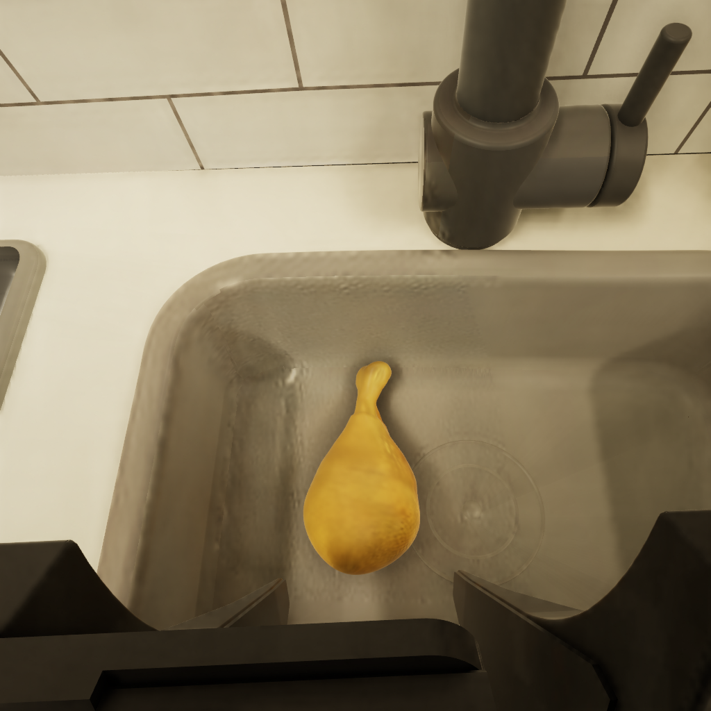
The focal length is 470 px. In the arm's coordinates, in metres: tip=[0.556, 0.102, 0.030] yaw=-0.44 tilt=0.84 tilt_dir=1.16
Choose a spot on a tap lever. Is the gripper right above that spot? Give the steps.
Tap lever: at (630, 146)
Spot straight below the gripper: (374, 578)
Error right in the image ≈ 0.089 m
Error up in the image ≈ 0.119 m
Image right, in the arm's axes = (cos(yaw), sin(yaw)) = (cos(-0.44), sin(-0.44)) = (0.905, -0.426)
Image up, in the arm's axes = (-sin(yaw), cos(yaw)) = (0.426, 0.905)
Move = error right · image right + error up · image up = 0.089 · (0.905, -0.426) + 0.119 · (0.426, 0.905) = (0.131, 0.070) m
Target = tip + move = (0.556, 0.102) + (0.131, 0.070) = (0.687, 0.172) m
Length of the move = √(0.131² + 0.070²) = 0.149 m
Lined up (within 0.02 m)? 0.149 ≥ 0.02, so no
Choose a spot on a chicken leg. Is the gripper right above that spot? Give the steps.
Chicken leg: at (372, 520)
Spot straight below the gripper: (374, 578)
Error right in the image ≈ 0.001 m
Error up in the image ≈ 0.021 m
Image right, in the arm's axes = (cos(yaw), sin(yaw)) = (cos(-0.44), sin(-0.44)) = (0.905, -0.426)
Image up, in the arm's axes = (-sin(yaw), cos(yaw)) = (0.426, 0.905)
Move = error right · image right + error up · image up = 0.001 · (0.905, -0.426) + 0.021 · (0.426, 0.905) = (0.010, 0.019) m
Target = tip + move = (0.556, 0.102) + (0.010, 0.019) = (0.566, 0.121) m
Length of the move = √(0.010² + 0.019²) = 0.021 m
Lined up (within 0.02 m)? 0.021 ≥ 0.02, so no
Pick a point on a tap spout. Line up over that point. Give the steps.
Tap spout: at (496, 94)
Spot straight below the gripper: (374, 578)
Error right in the image ≈ 0.044 m
Error up in the image ≈ 0.120 m
Image right, in the arm's axes = (cos(yaw), sin(yaw)) = (cos(-0.44), sin(-0.44)) = (0.905, -0.426)
Image up, in the arm's axes = (-sin(yaw), cos(yaw)) = (0.426, 0.905)
Move = error right · image right + error up · image up = 0.044 · (0.905, -0.426) + 0.120 · (0.426, 0.905) = (0.091, 0.090) m
Target = tip + move = (0.556, 0.102) + (0.091, 0.090) = (0.647, 0.192) m
Length of the move = √(0.091² + 0.090²) = 0.128 m
Lined up already (within 0.02 m)? 0.128 ≥ 0.02, so no
